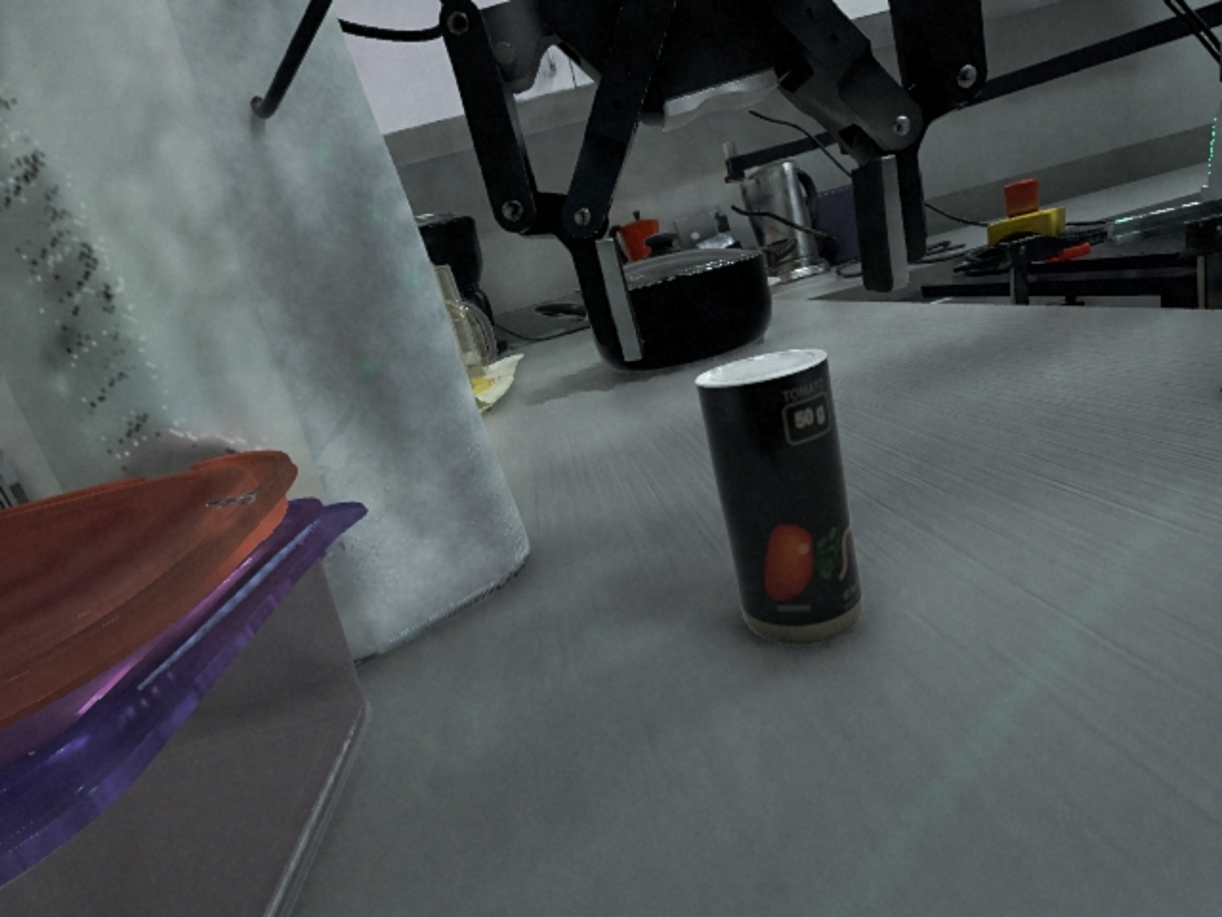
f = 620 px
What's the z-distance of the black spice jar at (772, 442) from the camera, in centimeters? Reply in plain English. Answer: 18.1 cm from the camera.
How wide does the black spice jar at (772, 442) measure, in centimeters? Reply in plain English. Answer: My estimate is 3.9 cm.
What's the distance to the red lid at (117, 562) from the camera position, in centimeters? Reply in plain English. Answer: Its depth is about 14.1 cm.
